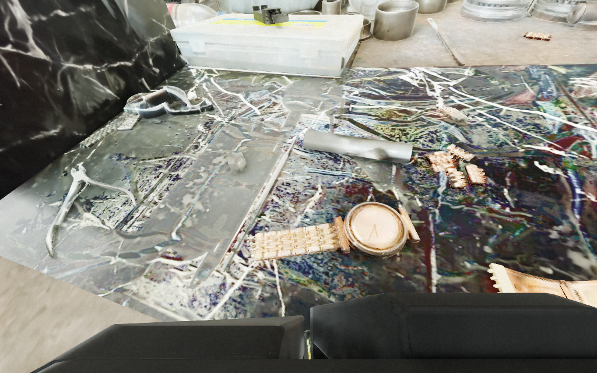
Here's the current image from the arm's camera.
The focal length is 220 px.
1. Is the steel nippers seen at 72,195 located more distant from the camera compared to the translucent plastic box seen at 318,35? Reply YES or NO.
NO
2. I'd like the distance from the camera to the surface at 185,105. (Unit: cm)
30.0 cm
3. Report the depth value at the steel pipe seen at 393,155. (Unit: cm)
18.7 cm
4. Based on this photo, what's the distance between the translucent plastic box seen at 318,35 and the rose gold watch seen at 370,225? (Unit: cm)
24.8 cm
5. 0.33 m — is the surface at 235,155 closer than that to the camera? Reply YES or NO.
YES
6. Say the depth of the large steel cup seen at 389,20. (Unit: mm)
350 mm
